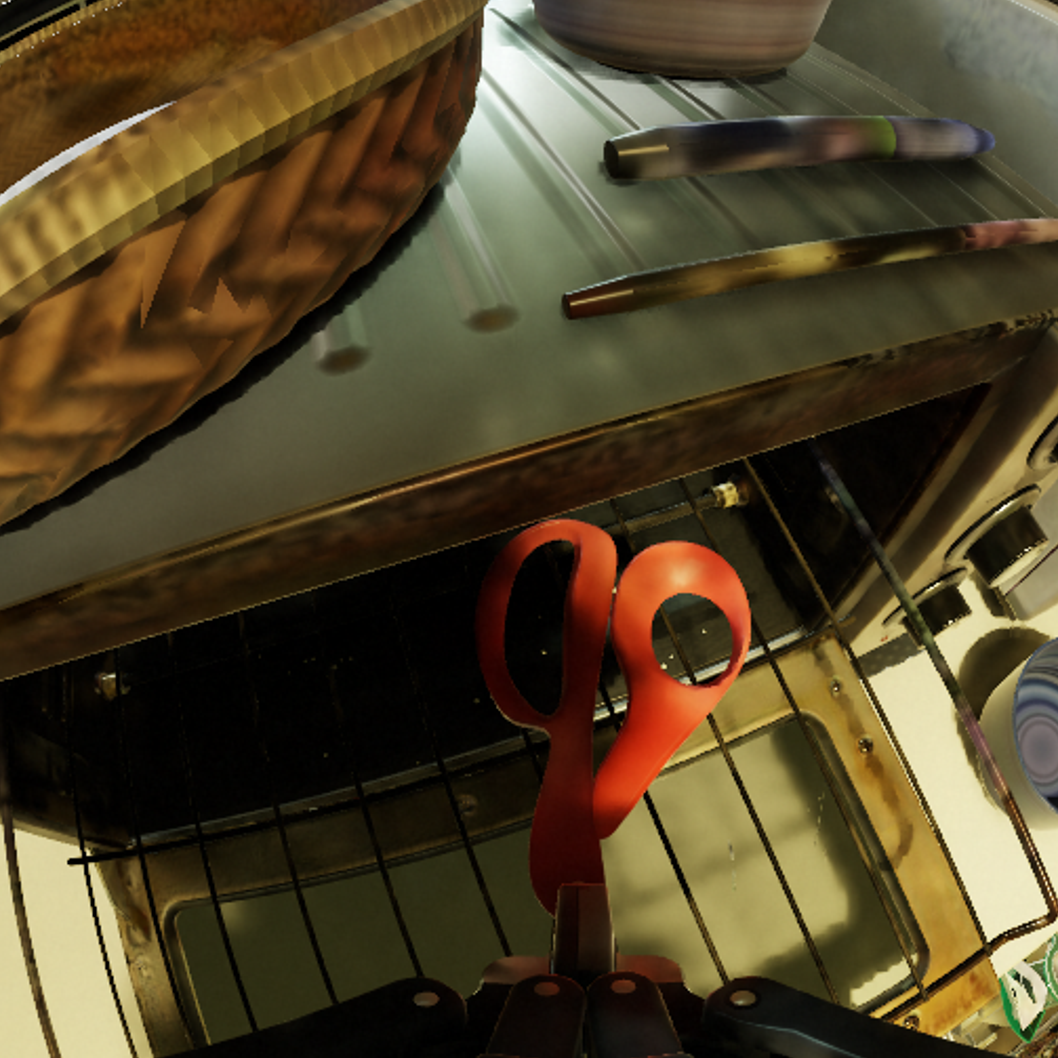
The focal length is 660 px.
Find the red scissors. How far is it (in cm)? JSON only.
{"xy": [615, 791], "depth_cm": 16.6}
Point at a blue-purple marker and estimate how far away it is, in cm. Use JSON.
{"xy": [852, 141], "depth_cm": 15.0}
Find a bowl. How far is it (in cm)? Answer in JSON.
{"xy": [682, 34], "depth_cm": 16.3}
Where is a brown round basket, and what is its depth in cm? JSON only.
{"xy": [251, 118], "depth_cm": 6.1}
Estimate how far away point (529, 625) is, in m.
0.282
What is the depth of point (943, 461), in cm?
16.8
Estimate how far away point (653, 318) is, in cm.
11.7
